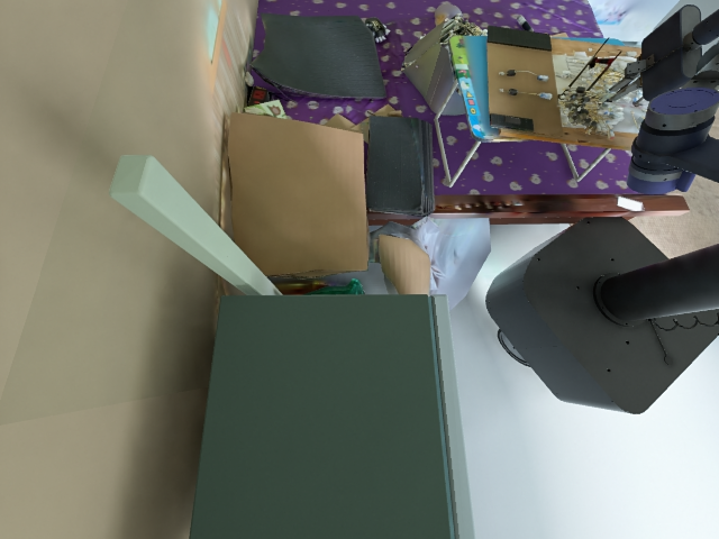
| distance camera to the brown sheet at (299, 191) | 91.6 cm |
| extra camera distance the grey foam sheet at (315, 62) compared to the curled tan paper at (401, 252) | 23.1 cm |
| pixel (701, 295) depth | 74.0 cm |
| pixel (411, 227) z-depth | 100.3 cm |
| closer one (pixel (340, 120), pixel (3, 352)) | Pixel (3, 352) |
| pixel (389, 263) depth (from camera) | 95.7 cm |
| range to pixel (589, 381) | 95.4 cm |
